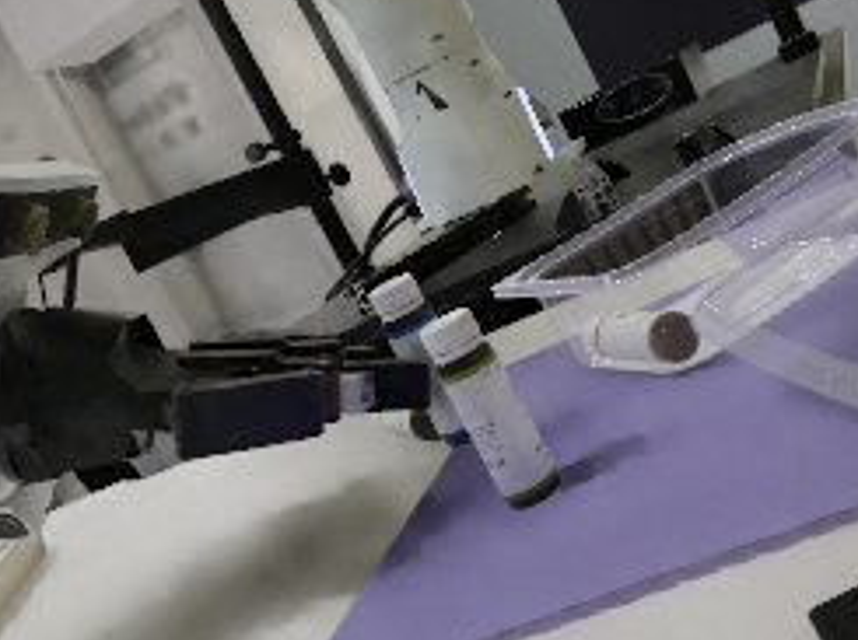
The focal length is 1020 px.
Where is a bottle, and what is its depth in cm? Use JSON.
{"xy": [537, 480], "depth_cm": 39.3}
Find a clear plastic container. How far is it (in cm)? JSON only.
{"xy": [800, 222], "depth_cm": 42.8}
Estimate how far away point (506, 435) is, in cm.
38.9
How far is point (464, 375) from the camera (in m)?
0.386
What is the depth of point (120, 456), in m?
0.423
